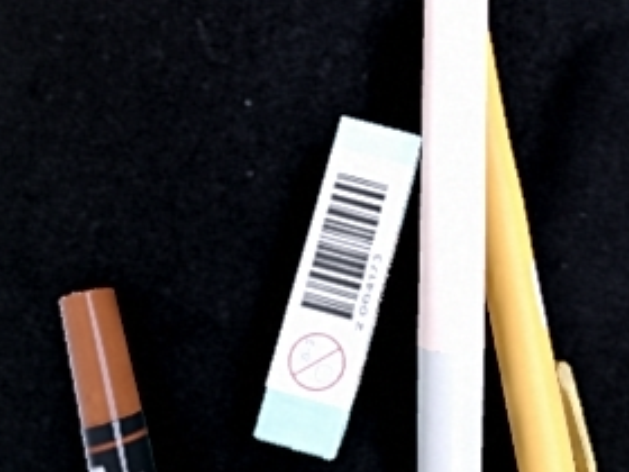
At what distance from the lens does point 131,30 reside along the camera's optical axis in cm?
11.7

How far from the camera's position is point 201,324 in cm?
10.8

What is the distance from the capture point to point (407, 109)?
0.10 m

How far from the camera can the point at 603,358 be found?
9.1 centimetres

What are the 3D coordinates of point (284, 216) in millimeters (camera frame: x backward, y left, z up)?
(-107, 4, 4)

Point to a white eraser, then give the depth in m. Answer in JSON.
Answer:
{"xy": [340, 331], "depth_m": 0.087}

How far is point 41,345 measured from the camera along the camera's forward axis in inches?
4.51

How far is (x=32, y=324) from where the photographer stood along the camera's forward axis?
0.12m

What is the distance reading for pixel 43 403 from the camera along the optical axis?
0.11 m

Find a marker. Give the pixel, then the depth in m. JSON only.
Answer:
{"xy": [115, 452], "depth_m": 0.098}

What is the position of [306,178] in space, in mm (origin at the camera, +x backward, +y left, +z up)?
(-106, -1, 12)

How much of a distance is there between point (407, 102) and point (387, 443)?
0.07 metres

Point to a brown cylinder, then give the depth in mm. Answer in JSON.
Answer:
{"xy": [104, 362], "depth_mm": 101}

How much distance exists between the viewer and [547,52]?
3.87 inches
